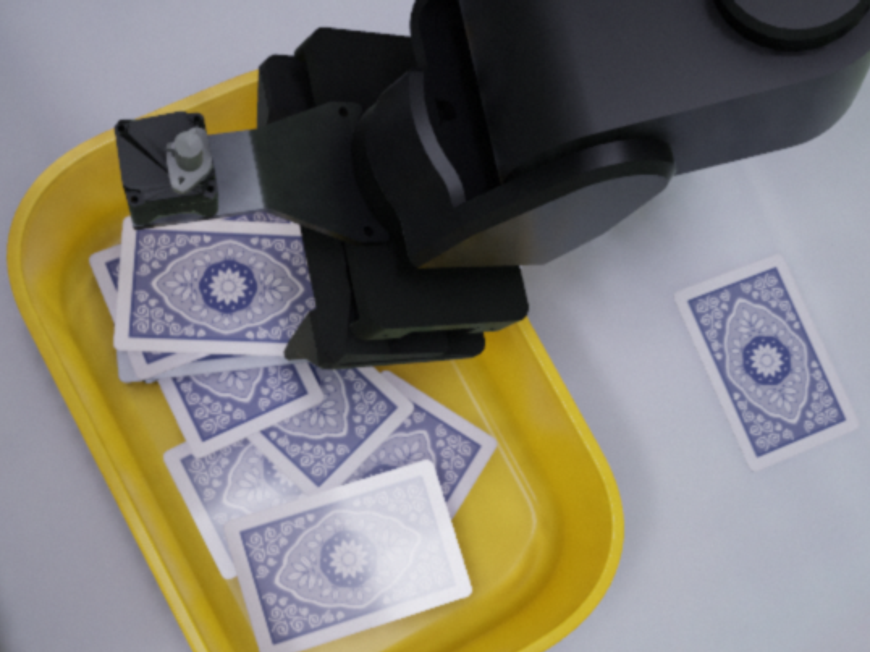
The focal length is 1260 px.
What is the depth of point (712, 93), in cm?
32.2
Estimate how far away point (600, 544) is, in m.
0.48
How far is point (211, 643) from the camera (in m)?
0.45
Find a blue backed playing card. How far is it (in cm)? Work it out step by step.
Location: (762, 389)
Edges: (727, 272), (806, 451)
Size in pixels = √((806 − 727)² + (451 − 272)²) = 196 px
Actual size ≈ 8.7 cm
Distance = focal length × actual size ÷ size in pixels = 1260 × 8.7 ÷ 196 = 55.9 cm
